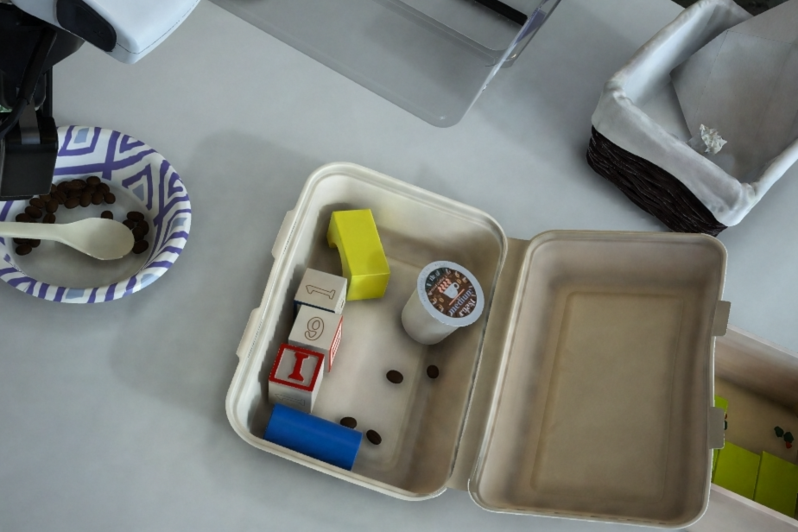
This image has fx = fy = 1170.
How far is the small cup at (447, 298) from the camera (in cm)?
84.0
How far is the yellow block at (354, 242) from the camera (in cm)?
86.1
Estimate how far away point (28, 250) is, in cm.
81.4
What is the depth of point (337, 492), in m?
0.76
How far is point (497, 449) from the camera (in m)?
0.76
